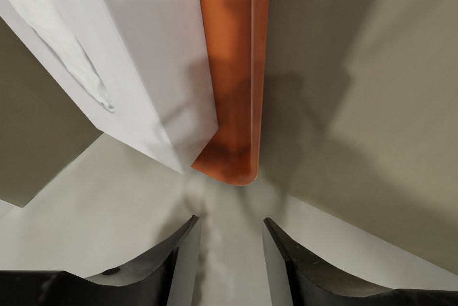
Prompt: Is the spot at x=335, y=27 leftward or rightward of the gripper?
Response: right

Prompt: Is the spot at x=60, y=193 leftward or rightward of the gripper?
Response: left

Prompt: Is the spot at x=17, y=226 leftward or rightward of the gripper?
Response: left

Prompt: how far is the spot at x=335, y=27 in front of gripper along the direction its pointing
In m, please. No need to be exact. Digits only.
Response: 0.04

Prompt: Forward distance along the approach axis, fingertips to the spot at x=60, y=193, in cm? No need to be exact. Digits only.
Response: 10

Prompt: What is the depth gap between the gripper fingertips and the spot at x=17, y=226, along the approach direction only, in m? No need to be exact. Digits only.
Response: 0.06

